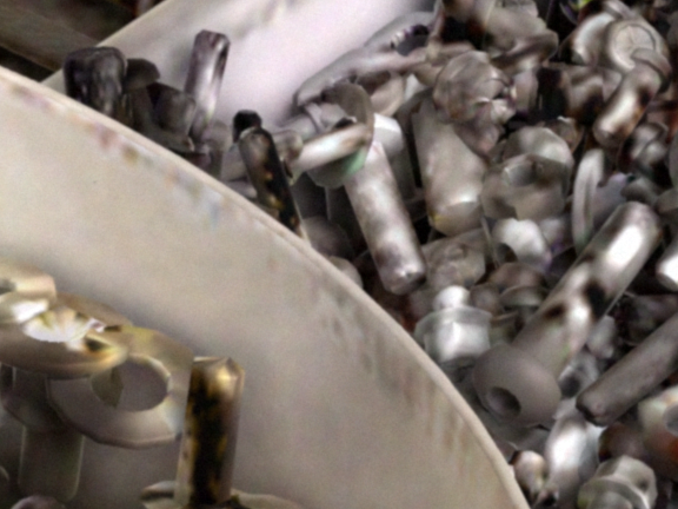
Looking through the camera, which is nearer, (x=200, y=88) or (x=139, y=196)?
(x=139, y=196)

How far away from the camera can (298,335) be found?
447 millimetres

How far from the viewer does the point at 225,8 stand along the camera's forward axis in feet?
1.679

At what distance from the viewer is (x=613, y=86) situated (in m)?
0.523

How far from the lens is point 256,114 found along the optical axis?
0.511 meters

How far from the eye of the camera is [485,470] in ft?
1.381

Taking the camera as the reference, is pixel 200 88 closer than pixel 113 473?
No

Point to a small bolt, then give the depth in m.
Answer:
(373,209), 0.512 m

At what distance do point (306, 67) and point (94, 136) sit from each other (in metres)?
0.066

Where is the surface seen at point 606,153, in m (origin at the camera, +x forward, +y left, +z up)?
(0.522, -0.027, 0.010)

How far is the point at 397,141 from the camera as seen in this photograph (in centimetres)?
51.8

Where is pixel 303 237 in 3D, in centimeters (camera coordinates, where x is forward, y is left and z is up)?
(51.2, 0.4, 0.2)

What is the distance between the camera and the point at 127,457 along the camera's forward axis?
47.0 cm

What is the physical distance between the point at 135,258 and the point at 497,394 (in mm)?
50

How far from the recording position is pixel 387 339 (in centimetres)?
43.6
